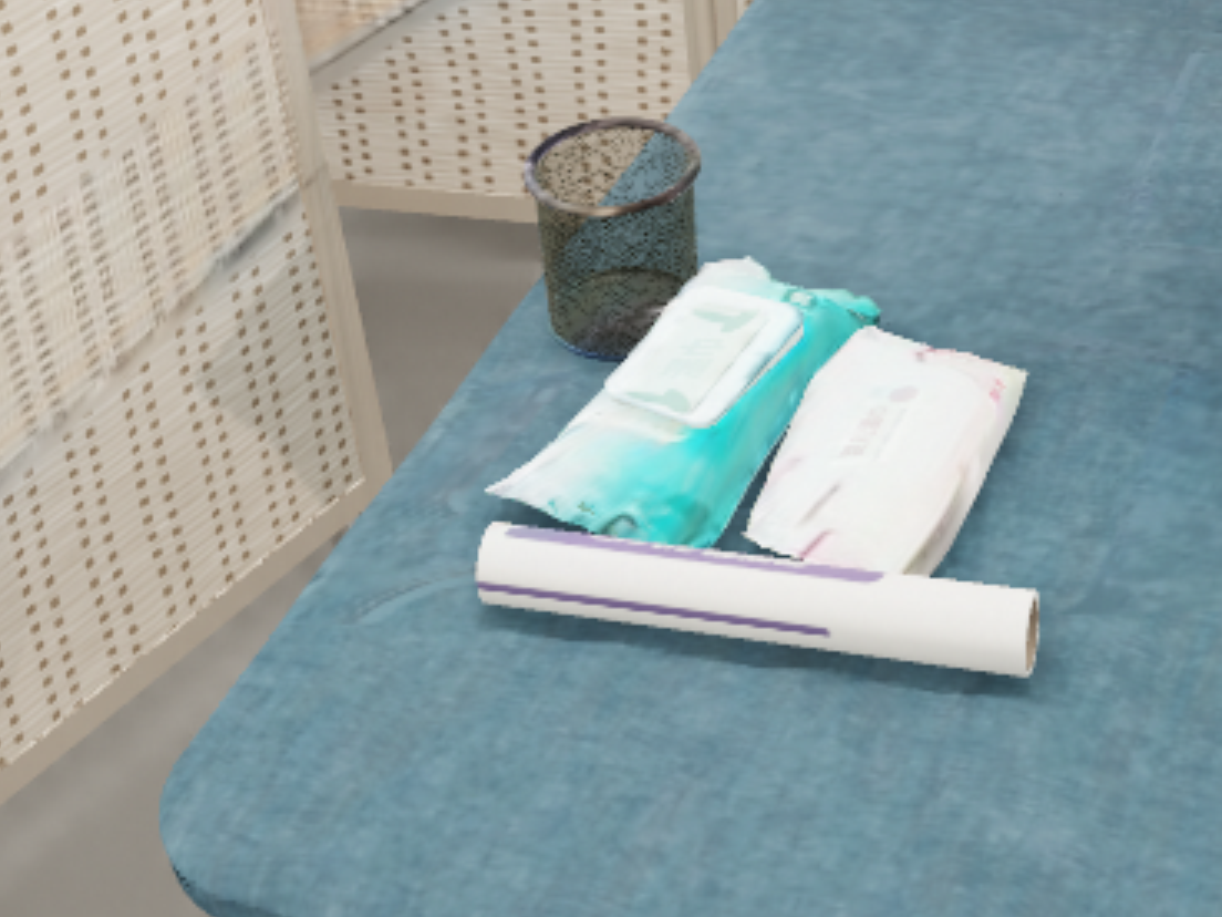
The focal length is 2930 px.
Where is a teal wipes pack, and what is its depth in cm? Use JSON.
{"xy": [632, 480], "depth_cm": 137.4}
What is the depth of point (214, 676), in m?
2.46
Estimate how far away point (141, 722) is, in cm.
242.4
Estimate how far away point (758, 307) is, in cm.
145.8
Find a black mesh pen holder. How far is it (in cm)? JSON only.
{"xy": [609, 181], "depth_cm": 155.1}
